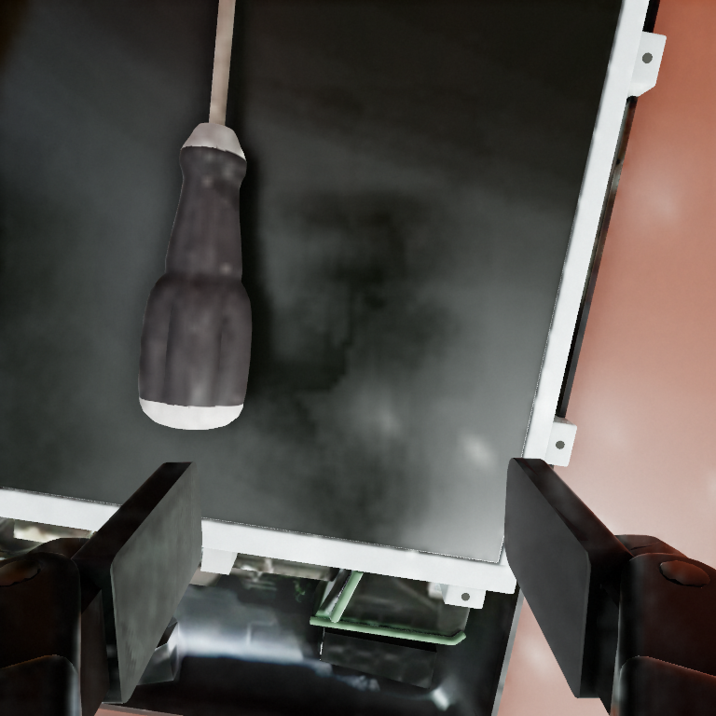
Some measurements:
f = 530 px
1. If you measured from the camera, would the point at 190,594 or the black handled screwdriver seen at 183,357 be closer?
The black handled screwdriver seen at 183,357
2. Give the depth of the point at 323,371 relative to the camera. (Unit: cm)
About 18.8 cm
3. Where along the depth axis is the point at 706,229, counting from the camera? (Unit: cm)
About 22.1 cm
4. is the point at 433,442 behind the point at 223,27 depth-wise
Reply YES or NO.
YES
5. From this vantage point, how far off is the point at 571,221? (Unit: cm)
About 18.0 cm
6. How far are the black handled screwdriver seen at 183,357 and the point at 706,229 from each other? (Unit: cm)
About 21.3 cm
